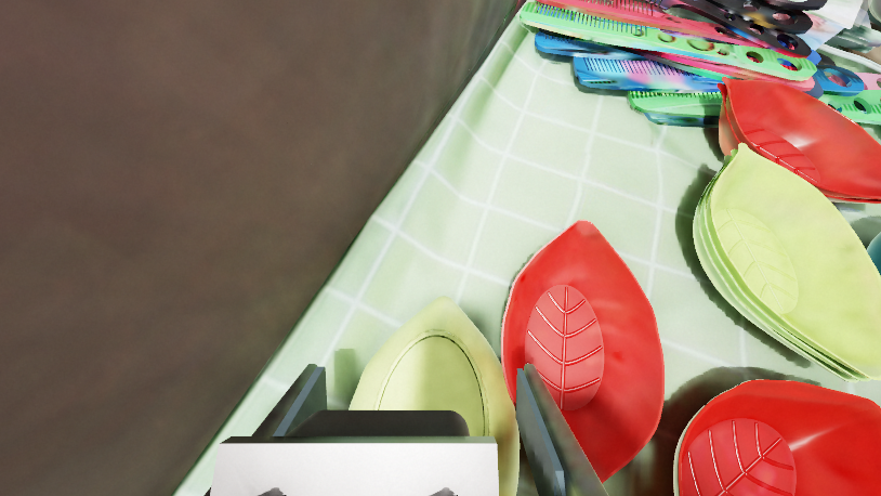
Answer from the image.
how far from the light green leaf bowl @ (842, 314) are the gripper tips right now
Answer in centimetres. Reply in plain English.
Estimated at 20.4 cm.
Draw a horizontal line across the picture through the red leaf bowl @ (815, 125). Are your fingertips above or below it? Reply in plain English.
In the picture, the fingertips are below the red leaf bowl @ (815, 125).
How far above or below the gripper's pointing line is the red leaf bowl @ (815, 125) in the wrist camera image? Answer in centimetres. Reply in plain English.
Approximately 11.3 cm up.
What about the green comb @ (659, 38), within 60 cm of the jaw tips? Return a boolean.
true
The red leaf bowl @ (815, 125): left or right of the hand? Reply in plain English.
Right for the red leaf bowl @ (815, 125).
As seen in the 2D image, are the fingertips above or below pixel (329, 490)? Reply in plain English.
In the 2D image, the fingertips are above pixel (329, 490).
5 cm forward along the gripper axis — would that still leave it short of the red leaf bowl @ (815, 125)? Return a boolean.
true
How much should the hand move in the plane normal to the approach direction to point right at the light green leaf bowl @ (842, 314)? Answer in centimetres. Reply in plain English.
It's 20.0 cm right and 1.5 cm up.
